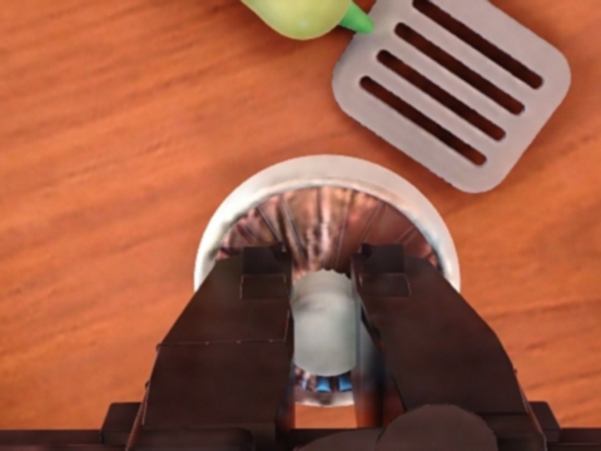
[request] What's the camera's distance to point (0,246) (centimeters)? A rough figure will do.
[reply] 18 centimeters
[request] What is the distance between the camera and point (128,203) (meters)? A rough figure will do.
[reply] 0.17 meters
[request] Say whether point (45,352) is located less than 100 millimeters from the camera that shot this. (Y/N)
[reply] N
